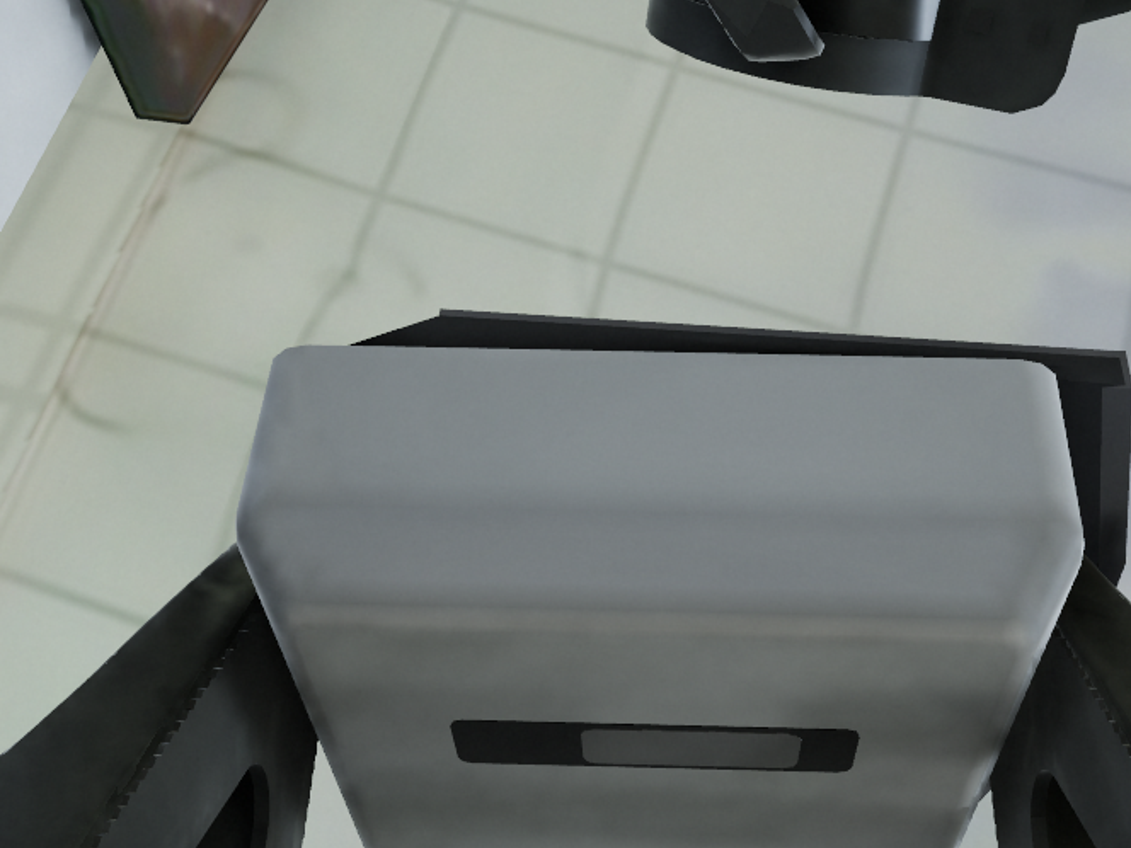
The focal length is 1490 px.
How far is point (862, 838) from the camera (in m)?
0.110
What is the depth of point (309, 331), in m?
0.403
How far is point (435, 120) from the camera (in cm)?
43.8
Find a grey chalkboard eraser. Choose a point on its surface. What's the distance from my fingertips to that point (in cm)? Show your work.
Where the fingertips would meet: pixel (650, 580), depth ~ 12.1 cm
Grey chalkboard eraser: pixel (590, 671), depth ~ 9.1 cm
Ahead = object depth - fingertip depth = 9.1 - 12.1 = -3.0 cm
Right of the fingertips ~ -0.4 cm
Down from the fingertips ~ 0.2 cm
Distance = sqrt(ahead**2 + right**2 + down**2) = sqrt((-3.0)**2 + (-0.4)**2 + 0.2**2) = 3.0 cm
